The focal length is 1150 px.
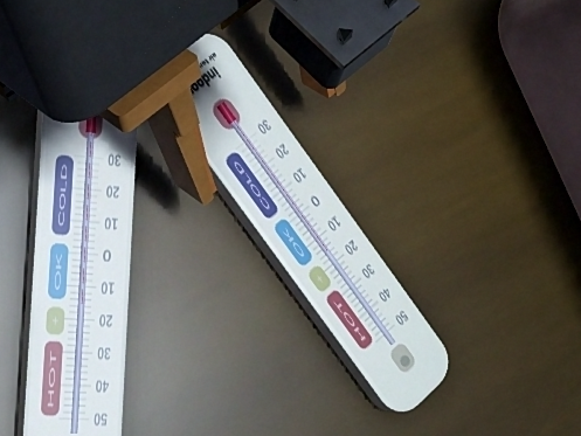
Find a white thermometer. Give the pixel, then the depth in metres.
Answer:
[324,278], 0.383 metres

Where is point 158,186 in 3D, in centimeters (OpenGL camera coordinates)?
(-4.3, 1.0, -37.1)

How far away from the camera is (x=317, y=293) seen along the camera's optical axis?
0.38m

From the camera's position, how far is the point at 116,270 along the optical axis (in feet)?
1.16

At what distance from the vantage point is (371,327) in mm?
389

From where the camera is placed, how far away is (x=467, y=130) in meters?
0.42

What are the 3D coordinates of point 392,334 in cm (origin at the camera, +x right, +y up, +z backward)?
(3.4, -3.9, -39.2)

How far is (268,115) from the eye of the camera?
380 mm

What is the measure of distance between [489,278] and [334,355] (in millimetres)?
67

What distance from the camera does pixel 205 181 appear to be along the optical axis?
0.34 metres

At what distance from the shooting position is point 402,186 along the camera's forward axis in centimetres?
40.9

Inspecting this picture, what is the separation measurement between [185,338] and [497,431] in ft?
0.40

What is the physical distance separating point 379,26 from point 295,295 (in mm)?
128

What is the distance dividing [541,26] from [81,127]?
0.532 feet

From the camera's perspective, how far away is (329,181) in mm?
397

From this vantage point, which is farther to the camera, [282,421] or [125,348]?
[282,421]
